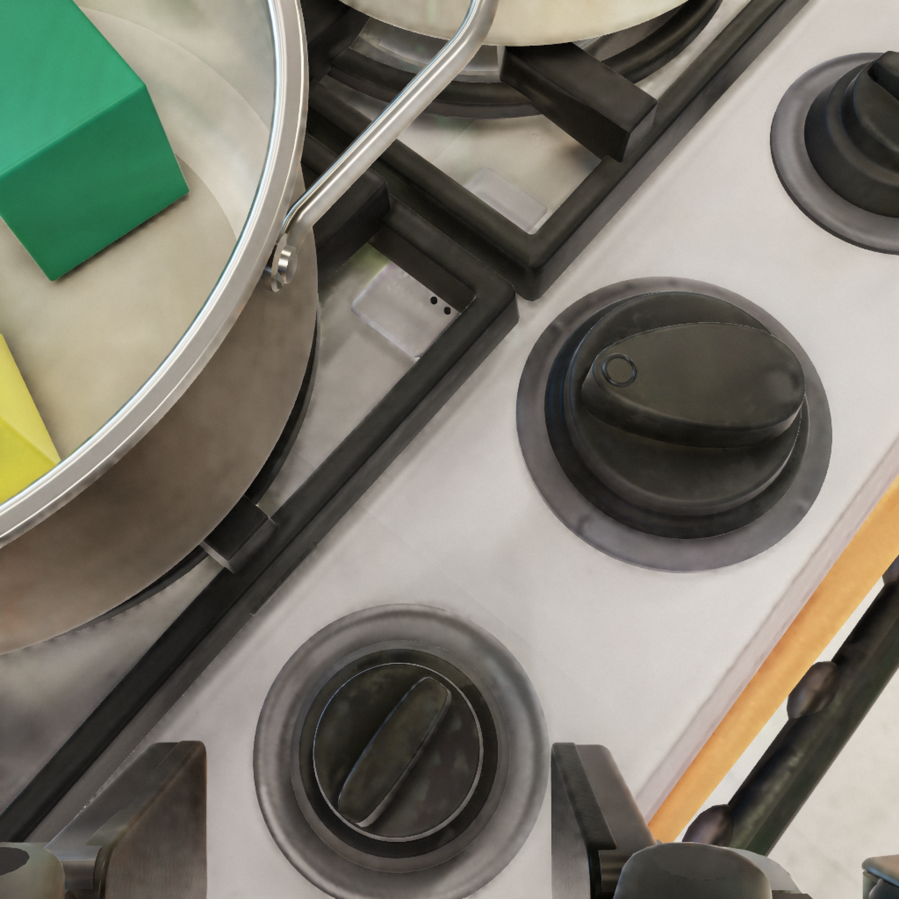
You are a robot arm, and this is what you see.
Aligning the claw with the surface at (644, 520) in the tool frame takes 1.7 inches right and 1.4 inches up.
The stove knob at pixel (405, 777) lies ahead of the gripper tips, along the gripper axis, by 1.0 inches.
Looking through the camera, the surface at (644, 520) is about 7.0 inches away.
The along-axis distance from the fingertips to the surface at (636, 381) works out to 1.7 inches.
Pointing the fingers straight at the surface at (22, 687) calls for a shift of 2.6 inches left and 0.3 inches up.
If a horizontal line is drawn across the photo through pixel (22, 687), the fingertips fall below it.
